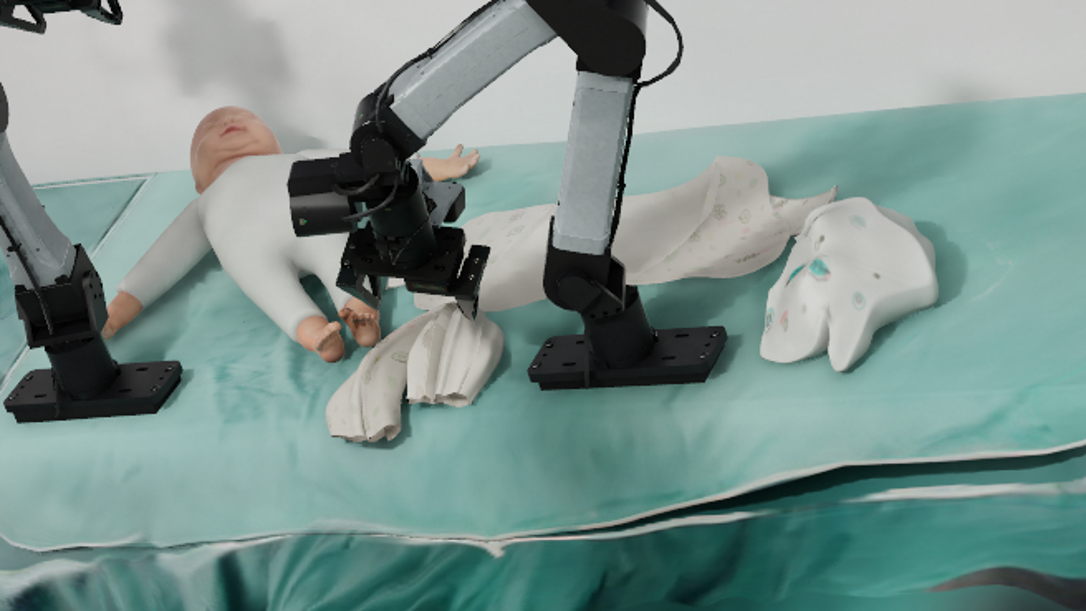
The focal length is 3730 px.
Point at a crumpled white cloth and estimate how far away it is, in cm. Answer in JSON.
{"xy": [459, 348], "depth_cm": 378.1}
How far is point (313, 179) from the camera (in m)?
3.607
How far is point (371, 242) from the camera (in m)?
3.708
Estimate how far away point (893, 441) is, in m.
3.517
